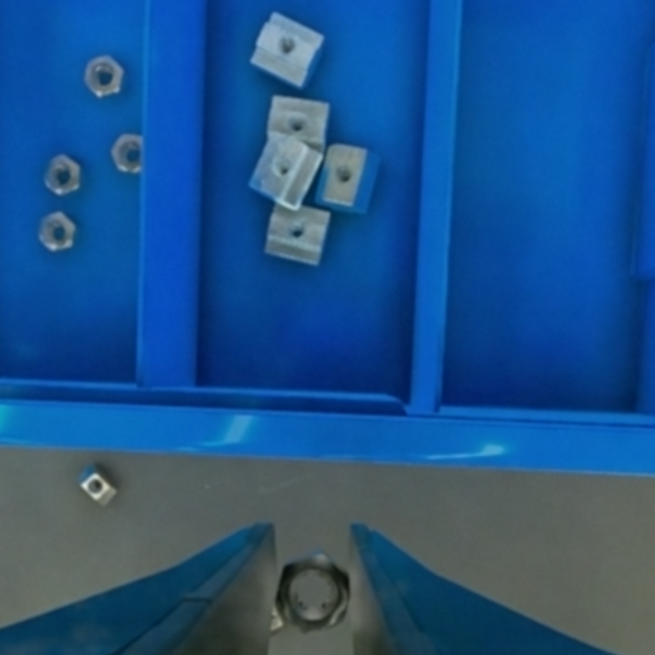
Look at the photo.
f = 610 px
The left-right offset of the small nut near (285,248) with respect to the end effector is 0.013 m left.
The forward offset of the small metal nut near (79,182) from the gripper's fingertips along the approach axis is 0.155 m.
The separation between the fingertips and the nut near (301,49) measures 0.179 m.
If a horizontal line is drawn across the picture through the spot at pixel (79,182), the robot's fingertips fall below it.
